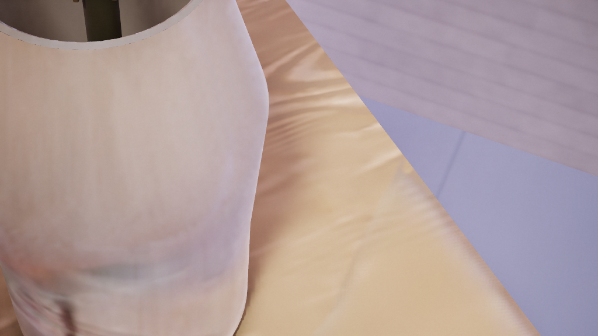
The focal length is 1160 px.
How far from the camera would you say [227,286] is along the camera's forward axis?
1.491 feet

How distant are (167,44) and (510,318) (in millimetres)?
241

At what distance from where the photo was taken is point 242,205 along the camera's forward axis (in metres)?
0.413

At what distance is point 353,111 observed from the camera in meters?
0.579

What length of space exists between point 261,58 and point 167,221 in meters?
0.234

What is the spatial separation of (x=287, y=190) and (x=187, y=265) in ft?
0.475

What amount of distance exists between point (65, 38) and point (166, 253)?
99 mm

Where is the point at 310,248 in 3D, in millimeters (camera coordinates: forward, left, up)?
(529, -5, -37)

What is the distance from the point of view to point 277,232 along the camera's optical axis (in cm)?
53.4

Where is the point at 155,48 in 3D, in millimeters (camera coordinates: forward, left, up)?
(336, 42, 35)

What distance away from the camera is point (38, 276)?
1.344 feet

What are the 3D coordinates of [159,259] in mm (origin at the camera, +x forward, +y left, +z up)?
(396, 48, -31)

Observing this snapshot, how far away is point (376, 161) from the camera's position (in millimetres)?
561

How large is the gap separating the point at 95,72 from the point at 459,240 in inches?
9.78

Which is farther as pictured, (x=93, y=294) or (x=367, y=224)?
(x=367, y=224)

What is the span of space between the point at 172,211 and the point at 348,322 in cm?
15.6

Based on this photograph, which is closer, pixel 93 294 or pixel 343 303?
pixel 93 294

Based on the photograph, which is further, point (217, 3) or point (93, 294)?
point (93, 294)

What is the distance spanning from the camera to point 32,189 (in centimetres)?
36.5

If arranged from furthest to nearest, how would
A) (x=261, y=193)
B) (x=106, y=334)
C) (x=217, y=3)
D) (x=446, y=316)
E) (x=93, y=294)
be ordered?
(x=261, y=193) > (x=446, y=316) > (x=106, y=334) > (x=93, y=294) > (x=217, y=3)

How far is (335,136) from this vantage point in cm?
56.9

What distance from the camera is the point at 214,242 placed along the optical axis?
1.346 ft

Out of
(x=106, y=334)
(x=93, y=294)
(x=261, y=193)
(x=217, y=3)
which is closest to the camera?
(x=217, y=3)
